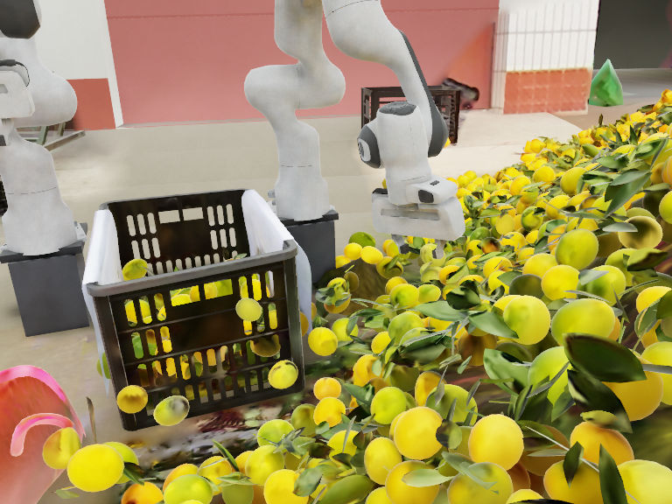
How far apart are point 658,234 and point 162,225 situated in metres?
1.047

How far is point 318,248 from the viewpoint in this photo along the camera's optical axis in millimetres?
1490

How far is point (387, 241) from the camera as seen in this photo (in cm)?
168.7

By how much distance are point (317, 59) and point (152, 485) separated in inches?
38.32

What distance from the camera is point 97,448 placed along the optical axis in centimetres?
71.7

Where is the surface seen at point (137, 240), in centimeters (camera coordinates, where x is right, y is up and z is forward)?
(-47.9, 2.9, 133.5)

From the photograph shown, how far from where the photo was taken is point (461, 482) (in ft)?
1.544

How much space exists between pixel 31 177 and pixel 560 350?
114.1 cm

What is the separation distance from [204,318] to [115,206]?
1.612ft

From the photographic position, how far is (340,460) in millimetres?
659

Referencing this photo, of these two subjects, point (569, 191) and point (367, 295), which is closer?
point (569, 191)

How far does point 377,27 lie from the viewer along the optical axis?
40.88 inches

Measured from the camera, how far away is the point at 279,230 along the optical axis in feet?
3.456

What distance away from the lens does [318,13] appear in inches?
48.80

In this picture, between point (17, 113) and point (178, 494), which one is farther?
point (17, 113)

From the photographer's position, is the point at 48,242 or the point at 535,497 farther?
the point at 48,242

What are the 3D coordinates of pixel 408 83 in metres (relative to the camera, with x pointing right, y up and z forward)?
(0.143, 0.334, 1.095)
